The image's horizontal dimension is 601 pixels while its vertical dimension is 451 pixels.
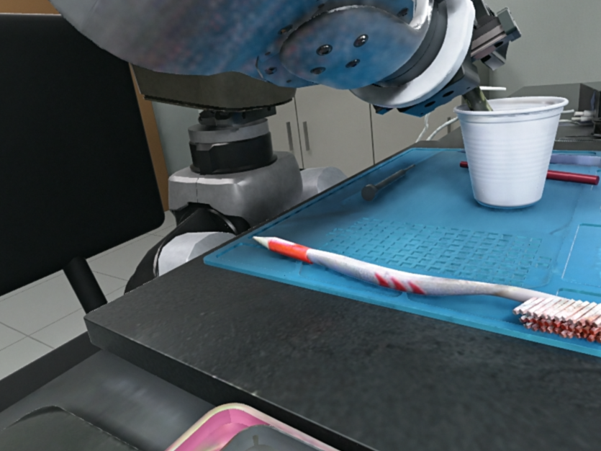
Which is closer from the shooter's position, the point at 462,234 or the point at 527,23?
the point at 462,234

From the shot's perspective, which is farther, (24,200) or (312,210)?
(24,200)

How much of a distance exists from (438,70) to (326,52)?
0.244 ft

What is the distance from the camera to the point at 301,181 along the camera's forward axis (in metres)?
0.52

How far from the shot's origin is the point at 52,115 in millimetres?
742

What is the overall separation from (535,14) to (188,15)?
7.140 ft

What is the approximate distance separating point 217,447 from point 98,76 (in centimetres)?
79.6

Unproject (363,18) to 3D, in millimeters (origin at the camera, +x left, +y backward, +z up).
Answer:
(-18, -126, 60)

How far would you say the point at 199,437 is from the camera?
15.7cm

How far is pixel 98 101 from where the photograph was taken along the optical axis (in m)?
0.80

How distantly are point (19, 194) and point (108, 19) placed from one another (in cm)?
73.4

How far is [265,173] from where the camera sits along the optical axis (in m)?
0.45

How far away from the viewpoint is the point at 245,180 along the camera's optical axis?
43.2cm

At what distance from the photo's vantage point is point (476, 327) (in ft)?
0.59

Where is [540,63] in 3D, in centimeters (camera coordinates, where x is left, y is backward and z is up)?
(-105.4, -186.7, 71.0)

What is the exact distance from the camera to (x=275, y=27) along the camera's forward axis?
4.67 inches

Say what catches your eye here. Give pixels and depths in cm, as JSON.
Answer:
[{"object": "dark red rod", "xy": [553, 176], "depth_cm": 33.4}, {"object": "plastic cup", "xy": [520, 153], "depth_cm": 26.7}, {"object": "toothbrush", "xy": [586, 313], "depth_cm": 15.7}]

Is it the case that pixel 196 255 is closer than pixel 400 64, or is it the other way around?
pixel 400 64
